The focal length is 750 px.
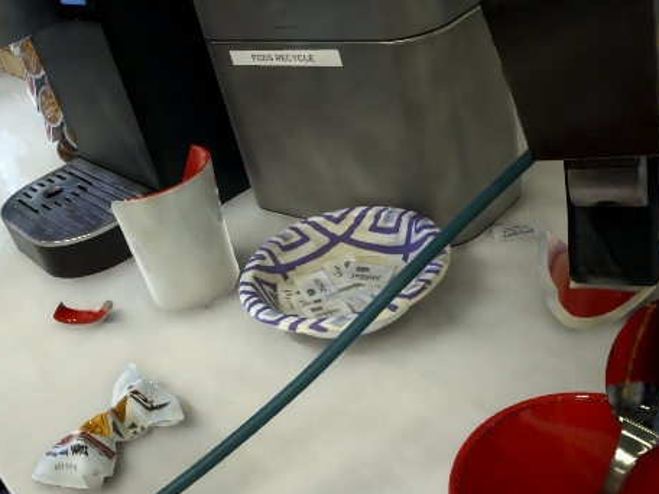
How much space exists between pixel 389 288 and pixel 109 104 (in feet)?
1.350

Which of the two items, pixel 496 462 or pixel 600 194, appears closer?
pixel 600 194

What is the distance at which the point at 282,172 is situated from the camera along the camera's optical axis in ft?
2.176

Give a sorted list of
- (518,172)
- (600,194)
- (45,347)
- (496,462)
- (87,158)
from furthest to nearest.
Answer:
(87,158)
(45,347)
(518,172)
(496,462)
(600,194)

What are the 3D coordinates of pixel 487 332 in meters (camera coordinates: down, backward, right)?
(0.056, -0.499, 0.101)

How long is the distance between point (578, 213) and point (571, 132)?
0.044 meters

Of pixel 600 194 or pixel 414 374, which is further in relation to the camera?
pixel 414 374

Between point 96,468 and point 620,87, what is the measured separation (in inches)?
15.40

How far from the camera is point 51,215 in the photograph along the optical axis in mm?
716

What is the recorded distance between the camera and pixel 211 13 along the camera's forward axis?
2.000 ft

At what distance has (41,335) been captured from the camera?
0.612 metres

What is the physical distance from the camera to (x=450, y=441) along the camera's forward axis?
428 millimetres

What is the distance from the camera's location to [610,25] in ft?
0.439

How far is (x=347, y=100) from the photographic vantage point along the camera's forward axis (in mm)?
564

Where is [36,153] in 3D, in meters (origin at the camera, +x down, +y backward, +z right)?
(-0.131, -1.014, -0.408)

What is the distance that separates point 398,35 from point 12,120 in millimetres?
883

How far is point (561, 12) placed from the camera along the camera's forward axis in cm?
13.3
